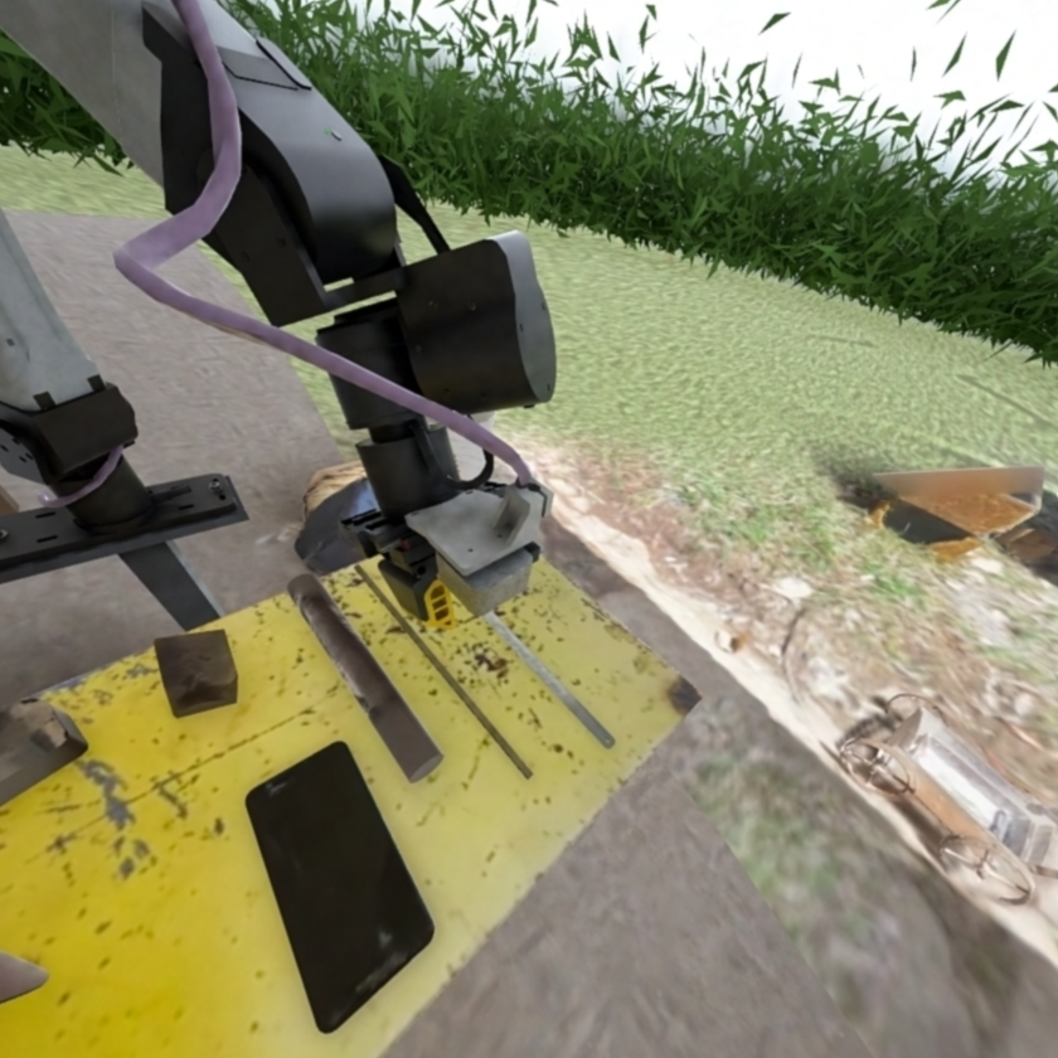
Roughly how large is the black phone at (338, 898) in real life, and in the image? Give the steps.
Physical size ~ 14.8 cm
Opposite edges: (278, 774), (381, 987)
Size in pixels = sqrt((381 - 278)**2 + (987 - 774)**2) = 237 px
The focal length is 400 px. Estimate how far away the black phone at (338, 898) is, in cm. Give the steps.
Distance = focal length * physical size / size in pixels = 400 * 14.8 / 237 = 25.0 cm
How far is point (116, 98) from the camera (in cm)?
14.9
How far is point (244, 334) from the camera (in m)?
0.10
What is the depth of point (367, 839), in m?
0.27
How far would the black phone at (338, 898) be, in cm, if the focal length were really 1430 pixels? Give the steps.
Distance = focal length * physical size / size in pixels = 1430 * 14.8 / 237 = 89.3 cm
